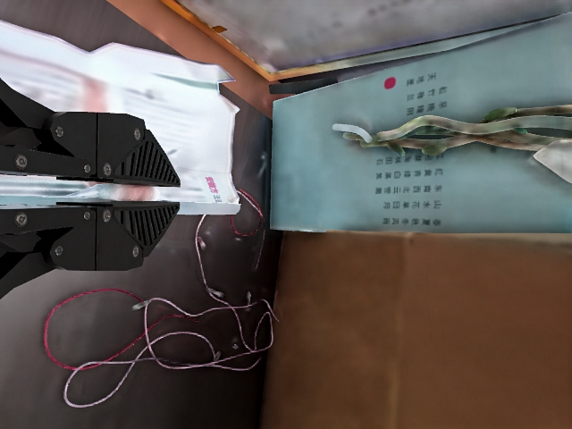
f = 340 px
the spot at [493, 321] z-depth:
0.203 m.
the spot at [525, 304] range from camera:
0.194 m.
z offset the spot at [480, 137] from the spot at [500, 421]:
0.034 m.
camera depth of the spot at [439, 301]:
0.224 m.
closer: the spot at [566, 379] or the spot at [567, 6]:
The spot at [566, 379].
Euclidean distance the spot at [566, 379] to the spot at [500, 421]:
0.043 m.
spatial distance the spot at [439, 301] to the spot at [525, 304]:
0.046 m.
